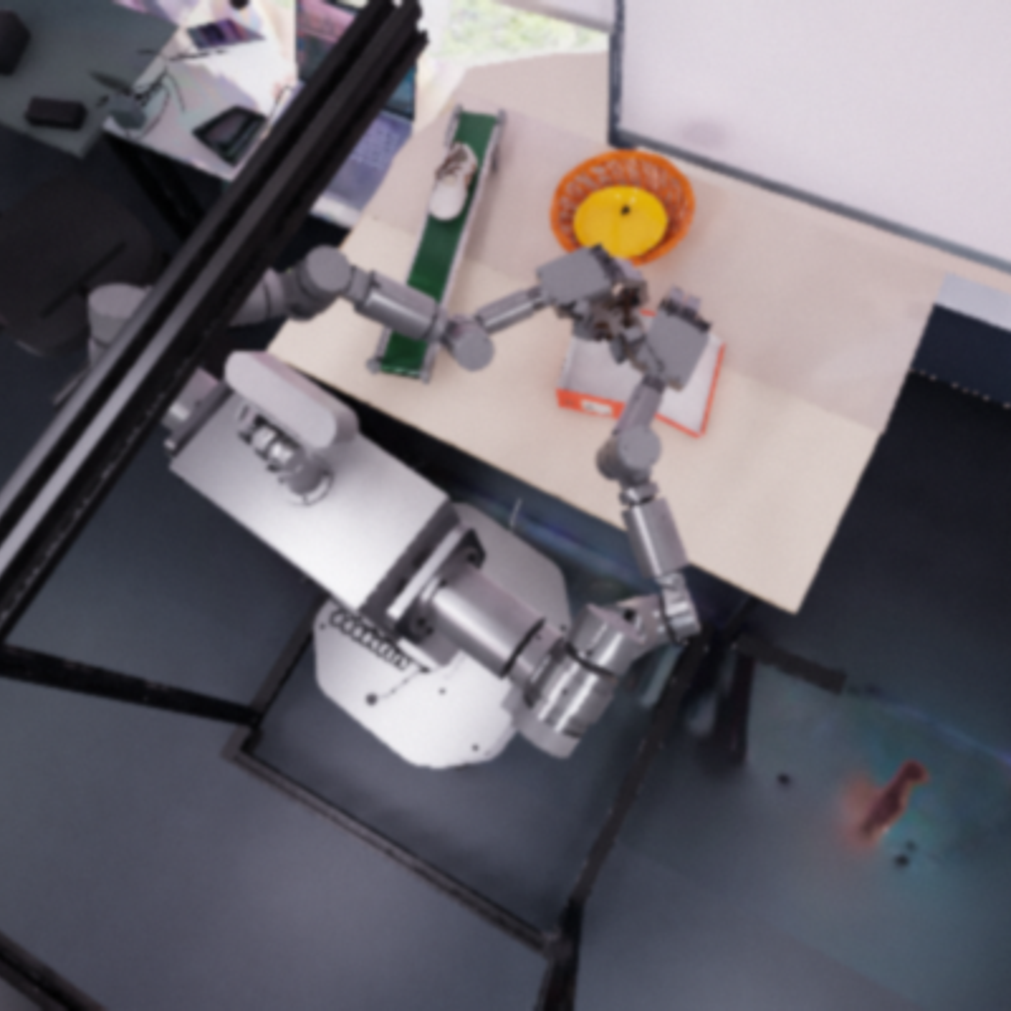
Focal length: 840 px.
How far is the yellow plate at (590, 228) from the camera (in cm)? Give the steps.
Physical size ≈ 19.9 cm
Edge pixels: (574, 222), (666, 222)
Size in the image = 666 - 574 = 92 px
Distance from the camera = focal length · physical size / size in the image = 840 · 19.9 / 92 = 181.7 cm
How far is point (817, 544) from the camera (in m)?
1.599
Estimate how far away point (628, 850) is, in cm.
211.9
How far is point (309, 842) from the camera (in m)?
2.187
